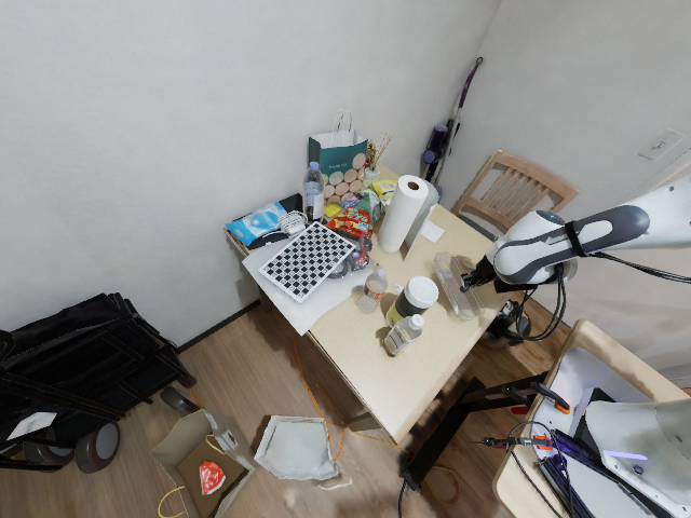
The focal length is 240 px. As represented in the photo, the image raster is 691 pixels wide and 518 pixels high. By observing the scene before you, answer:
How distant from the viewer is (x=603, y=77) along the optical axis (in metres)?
1.045

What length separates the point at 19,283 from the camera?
2.089 ft

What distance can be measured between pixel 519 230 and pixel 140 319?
1110 millimetres

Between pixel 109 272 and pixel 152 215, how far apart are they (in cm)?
24.4

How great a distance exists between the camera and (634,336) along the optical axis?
4.960 feet

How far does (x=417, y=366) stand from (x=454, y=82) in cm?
151.0

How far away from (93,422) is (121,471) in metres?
0.286

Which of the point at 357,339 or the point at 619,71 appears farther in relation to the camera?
the point at 619,71

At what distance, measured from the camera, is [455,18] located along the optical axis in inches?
40.85

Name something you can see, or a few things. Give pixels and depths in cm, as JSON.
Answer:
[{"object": "white carrier bag", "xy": [302, 457], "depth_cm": 98.2}, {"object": "white placemat", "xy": [308, 314], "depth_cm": 77.0}, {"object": "folded wagon", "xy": [107, 351], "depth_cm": 73.0}, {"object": "brown paper bag", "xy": [209, 455], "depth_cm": 94.5}, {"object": "white paper towel roll", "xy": [410, 219], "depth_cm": 83.1}, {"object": "clear bottle", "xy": [316, 192], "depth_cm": 85.9}]

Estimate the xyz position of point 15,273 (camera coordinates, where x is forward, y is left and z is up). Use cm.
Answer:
(61.7, 84.4, -3.7)

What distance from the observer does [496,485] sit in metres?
0.549

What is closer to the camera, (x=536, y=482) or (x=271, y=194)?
(x=536, y=482)

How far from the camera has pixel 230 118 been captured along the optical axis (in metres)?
0.709

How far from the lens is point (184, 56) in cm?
55.6

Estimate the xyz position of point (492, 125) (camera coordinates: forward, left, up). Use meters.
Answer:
(1.427, -0.873, 0.790)

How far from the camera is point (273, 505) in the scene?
1040mm

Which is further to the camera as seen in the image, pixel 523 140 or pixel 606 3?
pixel 523 140
